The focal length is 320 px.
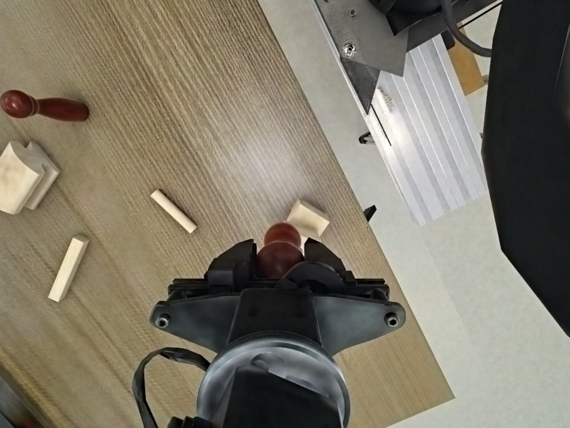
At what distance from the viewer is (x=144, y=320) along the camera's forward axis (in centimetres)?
32.0

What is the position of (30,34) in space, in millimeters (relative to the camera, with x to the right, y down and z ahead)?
(-207, -146, 257)

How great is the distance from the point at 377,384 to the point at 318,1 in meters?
0.37

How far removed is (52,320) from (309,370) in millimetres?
347

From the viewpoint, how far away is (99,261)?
305 millimetres

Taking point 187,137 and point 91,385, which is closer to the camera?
point 187,137

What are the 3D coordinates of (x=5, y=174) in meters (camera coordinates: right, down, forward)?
(-0.224, -0.032, 0.253)

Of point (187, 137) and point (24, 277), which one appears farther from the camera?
point (24, 277)

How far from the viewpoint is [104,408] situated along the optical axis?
34.6 cm

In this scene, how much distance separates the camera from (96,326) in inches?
12.66

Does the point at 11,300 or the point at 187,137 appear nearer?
the point at 187,137

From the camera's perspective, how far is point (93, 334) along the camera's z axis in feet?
1.06

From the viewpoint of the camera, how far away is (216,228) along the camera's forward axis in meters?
0.30

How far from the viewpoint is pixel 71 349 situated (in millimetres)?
328

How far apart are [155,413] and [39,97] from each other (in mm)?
334

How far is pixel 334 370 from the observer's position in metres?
0.08

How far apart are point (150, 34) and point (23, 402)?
40.1 cm
